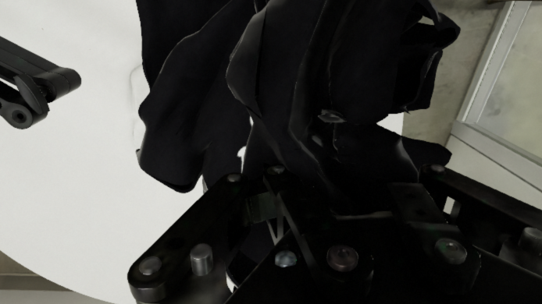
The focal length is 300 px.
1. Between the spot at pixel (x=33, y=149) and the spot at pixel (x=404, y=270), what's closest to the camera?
the spot at pixel (x=404, y=270)
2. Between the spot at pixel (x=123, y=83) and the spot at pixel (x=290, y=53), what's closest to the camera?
the spot at pixel (x=290, y=53)
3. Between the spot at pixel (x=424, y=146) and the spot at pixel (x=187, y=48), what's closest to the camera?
the spot at pixel (x=187, y=48)
